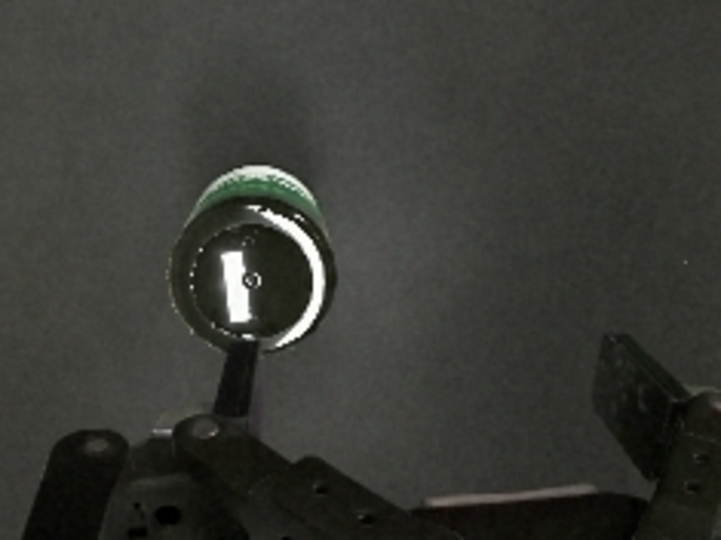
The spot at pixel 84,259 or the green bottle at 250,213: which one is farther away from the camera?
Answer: The spot at pixel 84,259 is deeper.
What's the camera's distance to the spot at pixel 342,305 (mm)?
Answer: 372 mm or so.
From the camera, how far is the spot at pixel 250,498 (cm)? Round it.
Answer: It's about 9 cm away.
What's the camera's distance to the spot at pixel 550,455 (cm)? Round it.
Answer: It's roughly 42 cm from the lens.
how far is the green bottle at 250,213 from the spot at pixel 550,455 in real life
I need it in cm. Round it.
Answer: Around 29 cm.
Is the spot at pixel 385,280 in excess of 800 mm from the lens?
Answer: no
